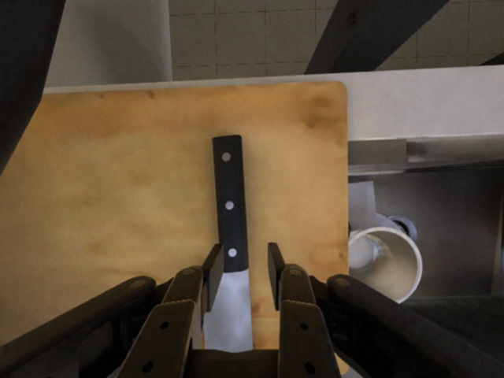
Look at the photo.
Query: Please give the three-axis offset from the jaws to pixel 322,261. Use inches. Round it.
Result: 3 inches right, 1 inch down and 1 inch forward
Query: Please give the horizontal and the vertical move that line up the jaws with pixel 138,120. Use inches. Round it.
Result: 4 inches left and 4 inches up
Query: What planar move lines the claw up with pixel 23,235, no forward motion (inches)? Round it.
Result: 9 inches left and 0 inches up
